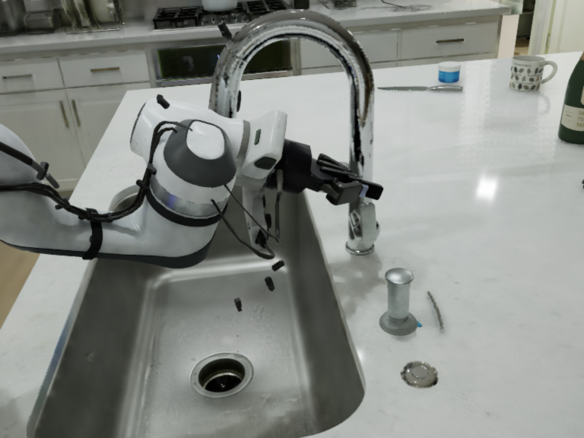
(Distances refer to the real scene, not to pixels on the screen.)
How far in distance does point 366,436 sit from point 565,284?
16.52 inches

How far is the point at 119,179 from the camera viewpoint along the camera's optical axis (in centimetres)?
126.3

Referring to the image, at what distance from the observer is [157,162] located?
63.6 cm

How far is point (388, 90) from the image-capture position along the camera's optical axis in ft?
5.762

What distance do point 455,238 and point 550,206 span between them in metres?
0.226

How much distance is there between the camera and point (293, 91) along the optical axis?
181.0 cm

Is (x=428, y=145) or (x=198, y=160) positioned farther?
(x=428, y=145)

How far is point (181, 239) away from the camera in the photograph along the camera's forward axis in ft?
2.188

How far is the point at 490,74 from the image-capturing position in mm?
1861

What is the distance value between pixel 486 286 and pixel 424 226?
0.636ft

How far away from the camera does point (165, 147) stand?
0.633 metres

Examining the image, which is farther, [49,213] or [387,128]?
[387,128]

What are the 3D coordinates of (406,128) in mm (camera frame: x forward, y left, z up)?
(1453, -301, 239)

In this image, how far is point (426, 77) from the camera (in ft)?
6.140

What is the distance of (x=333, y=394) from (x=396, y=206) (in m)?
0.380

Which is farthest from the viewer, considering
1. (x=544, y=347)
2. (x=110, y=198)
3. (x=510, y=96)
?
(x=510, y=96)

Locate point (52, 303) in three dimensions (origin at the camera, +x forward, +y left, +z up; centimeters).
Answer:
(86.2, 37.4, -13.1)
